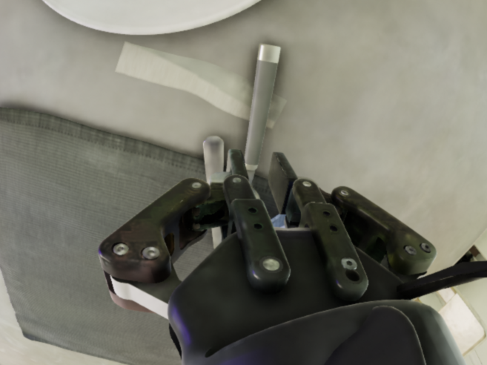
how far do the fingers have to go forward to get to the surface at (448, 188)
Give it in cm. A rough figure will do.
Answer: 5 cm.
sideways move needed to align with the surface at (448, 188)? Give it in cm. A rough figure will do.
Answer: Right 25 cm.
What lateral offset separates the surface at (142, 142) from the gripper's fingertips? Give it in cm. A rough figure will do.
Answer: Left 8 cm.
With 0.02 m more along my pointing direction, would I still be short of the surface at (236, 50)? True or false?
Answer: True.
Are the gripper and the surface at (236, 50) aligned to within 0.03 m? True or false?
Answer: False.
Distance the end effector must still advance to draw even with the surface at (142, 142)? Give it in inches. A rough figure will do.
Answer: 2 in.
